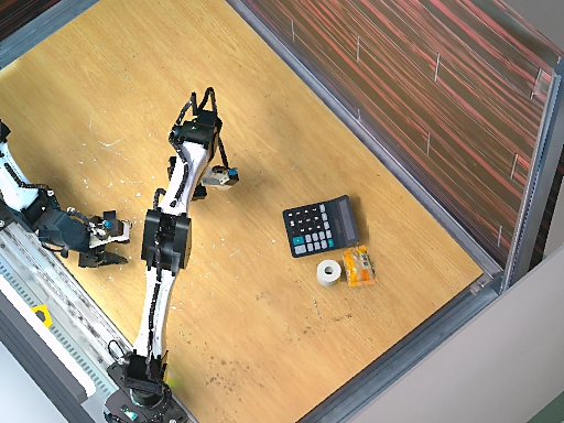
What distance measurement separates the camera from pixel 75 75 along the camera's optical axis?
4417 millimetres

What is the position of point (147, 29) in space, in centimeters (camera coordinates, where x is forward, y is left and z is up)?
(446.9, 31.4, 42.4)

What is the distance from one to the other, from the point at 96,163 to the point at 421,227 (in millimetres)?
742

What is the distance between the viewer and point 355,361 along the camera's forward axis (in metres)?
4.11

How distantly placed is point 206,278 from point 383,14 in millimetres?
745

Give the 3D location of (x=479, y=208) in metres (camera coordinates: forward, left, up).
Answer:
(4.108, -0.423, 0.006)

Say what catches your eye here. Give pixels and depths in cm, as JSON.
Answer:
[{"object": "snack packet", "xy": [356, 270], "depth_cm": 418.6}, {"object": "black calculator", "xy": [332, 219], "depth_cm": 423.9}, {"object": "white tape roll", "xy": [335, 266], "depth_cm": 417.6}]

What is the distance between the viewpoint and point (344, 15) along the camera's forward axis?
13.166 feet

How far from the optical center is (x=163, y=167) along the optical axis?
431.5cm

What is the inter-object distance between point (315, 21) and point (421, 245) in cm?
54.2

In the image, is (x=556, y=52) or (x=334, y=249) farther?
(x=334, y=249)

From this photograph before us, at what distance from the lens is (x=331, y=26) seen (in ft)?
13.51

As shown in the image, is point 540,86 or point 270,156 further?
point 270,156

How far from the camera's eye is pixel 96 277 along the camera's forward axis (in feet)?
13.78

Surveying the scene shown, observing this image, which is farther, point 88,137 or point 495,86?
point 88,137

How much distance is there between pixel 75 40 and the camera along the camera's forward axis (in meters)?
4.46

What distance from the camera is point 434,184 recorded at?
424.1 centimetres

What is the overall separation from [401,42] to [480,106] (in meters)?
0.22
